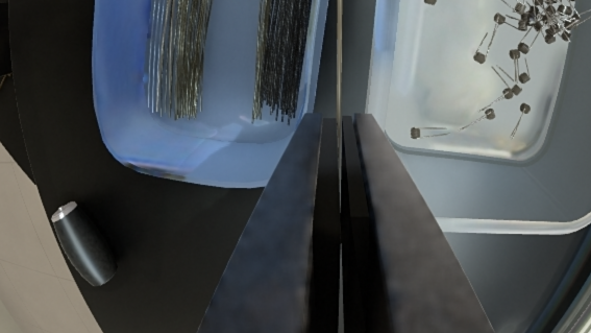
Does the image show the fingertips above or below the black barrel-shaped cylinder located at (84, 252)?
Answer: Above
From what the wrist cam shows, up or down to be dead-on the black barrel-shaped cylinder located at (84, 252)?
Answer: Down
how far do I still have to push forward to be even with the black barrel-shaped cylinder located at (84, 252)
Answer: 37 millimeters
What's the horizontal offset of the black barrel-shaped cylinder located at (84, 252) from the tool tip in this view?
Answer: Left: 139 millimeters
